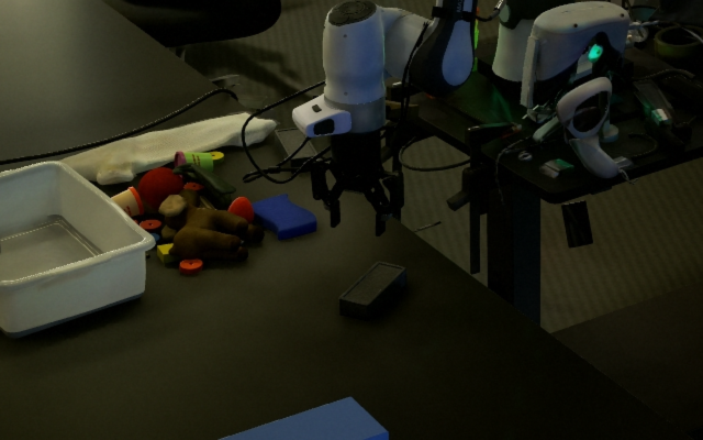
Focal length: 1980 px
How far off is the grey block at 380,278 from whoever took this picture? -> about 2.94 meters
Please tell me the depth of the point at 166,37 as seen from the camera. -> about 4.79 meters
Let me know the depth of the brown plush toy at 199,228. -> about 3.06 meters
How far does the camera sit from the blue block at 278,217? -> about 3.16 meters
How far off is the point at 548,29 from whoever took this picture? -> about 3.04 meters
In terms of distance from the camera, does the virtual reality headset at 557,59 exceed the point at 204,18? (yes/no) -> no
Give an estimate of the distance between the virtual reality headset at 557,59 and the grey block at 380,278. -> about 0.45 meters
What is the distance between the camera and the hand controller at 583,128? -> about 3.07 meters
